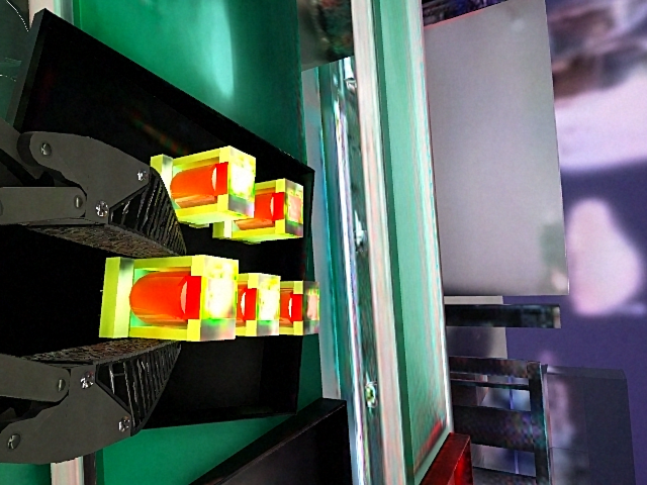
Measured from the camera, pixel x=110, y=443 is 0.128 m away.
Depth comparison of pixel x=83, y=221 and the yellow transformer @ x=164, y=294: the farther is the yellow transformer @ x=164, y=294.
Pixel x=104, y=316 has a depth from the camera of 0.175 m.
The vector from pixel x=289, y=480 to the yellow transformer @ x=164, y=294 has a length of 0.221 m.
Relative to the camera, pixel x=289, y=480 sits at a depth of 0.320 m.
